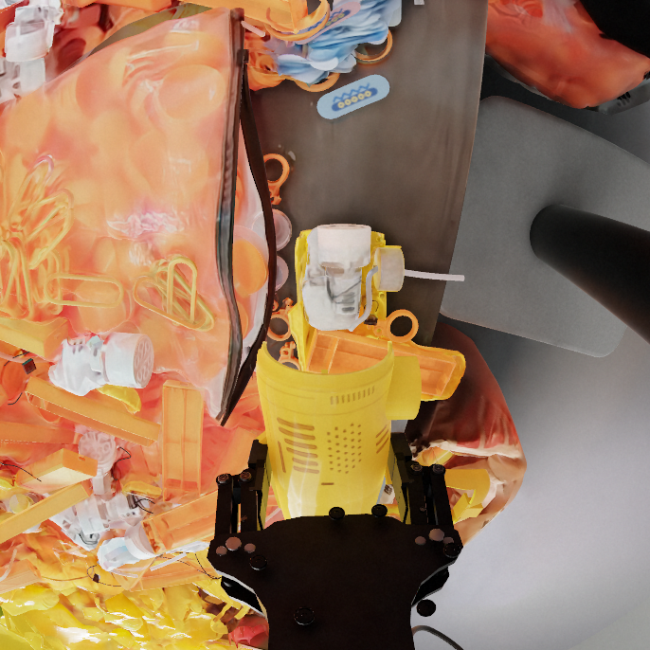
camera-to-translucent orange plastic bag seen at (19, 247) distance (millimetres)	158
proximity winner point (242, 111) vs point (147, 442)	point (242, 111)
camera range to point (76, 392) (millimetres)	192
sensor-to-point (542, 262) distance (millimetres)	650
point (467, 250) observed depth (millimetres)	671
